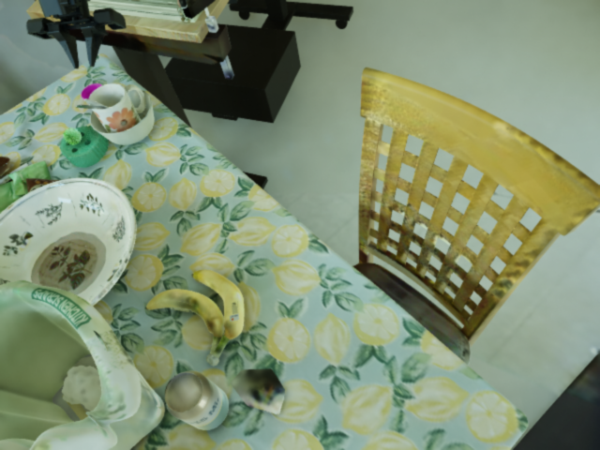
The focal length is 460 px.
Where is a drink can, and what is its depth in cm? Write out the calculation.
Location: (212, 403)
Edges: (185, 422), (208, 378)
Apparent size = √((208 - 185)² + (422 - 378)²) = 50 px
True size ≈ 6.7 cm
Depth = focal length × true size / apparent size = 460 × 6.7 / 50 = 61.6 cm
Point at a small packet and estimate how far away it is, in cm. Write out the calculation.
Location: (264, 382)
Edges: (232, 379), (284, 394)
Apparent size = √((284 - 232)² + (394 - 379)²) = 54 px
True size ≈ 9.2 cm
Depth = focal length × true size / apparent size = 460 × 9.2 / 54 = 78.4 cm
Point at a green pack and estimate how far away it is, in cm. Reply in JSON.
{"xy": [37, 171], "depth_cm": 105.3}
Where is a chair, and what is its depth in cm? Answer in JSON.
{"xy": [498, 144], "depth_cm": 71.6}
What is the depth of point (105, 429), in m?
0.531
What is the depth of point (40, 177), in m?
1.042
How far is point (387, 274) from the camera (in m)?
1.142
